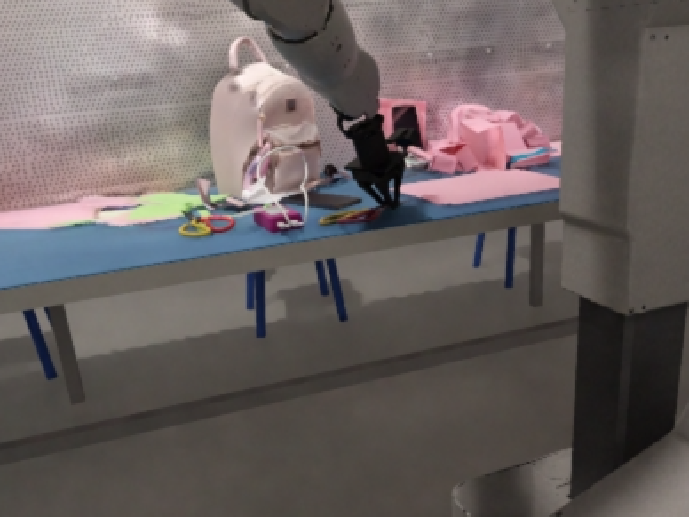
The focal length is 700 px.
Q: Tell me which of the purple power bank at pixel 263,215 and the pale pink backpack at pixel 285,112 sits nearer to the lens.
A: the purple power bank
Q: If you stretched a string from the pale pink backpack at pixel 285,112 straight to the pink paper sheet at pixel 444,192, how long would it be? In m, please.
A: approximately 0.38 metres
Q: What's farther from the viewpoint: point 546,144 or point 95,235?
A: point 546,144
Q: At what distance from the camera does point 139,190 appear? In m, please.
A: approximately 1.65 metres
